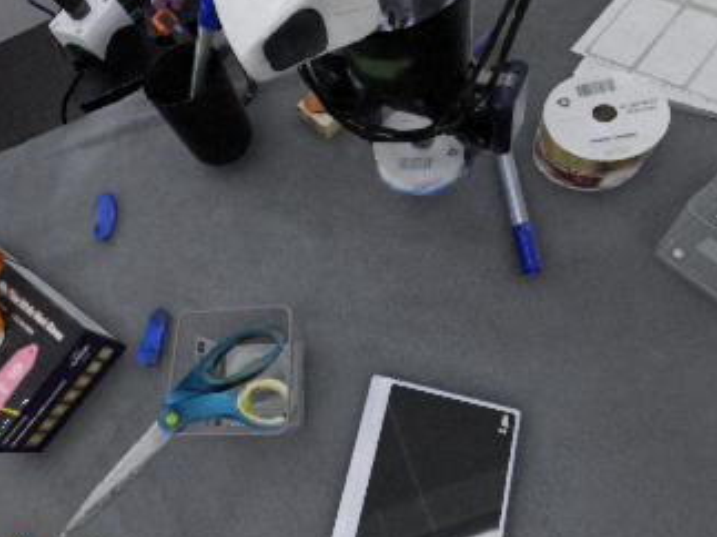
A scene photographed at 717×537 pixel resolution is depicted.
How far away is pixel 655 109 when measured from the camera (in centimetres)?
39.3

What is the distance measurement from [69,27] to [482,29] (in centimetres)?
52.9

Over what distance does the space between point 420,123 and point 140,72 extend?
0.45 metres

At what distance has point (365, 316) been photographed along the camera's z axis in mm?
400

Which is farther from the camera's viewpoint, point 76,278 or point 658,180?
point 76,278

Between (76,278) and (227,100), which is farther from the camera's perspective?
(76,278)

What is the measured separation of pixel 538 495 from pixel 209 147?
449 millimetres

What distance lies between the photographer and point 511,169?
42.5 cm

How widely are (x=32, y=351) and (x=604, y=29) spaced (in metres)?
0.67

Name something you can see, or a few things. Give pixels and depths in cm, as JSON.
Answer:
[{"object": "black cup", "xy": [205, 127], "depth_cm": 43.3}, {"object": "scissors", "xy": [194, 404], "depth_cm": 30.8}]

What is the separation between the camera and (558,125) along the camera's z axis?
1.313 feet

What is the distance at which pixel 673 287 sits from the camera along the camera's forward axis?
373 mm

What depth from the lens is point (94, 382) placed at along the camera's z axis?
40.4 cm

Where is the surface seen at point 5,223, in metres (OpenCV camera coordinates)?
(-0.456, -0.056, 0.518)

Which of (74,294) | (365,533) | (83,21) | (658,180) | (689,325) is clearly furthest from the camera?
(83,21)

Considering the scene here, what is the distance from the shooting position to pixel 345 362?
0.38m

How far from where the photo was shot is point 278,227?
1.495 feet

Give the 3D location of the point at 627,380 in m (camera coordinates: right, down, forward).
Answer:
(0.214, 0.093, 0.347)
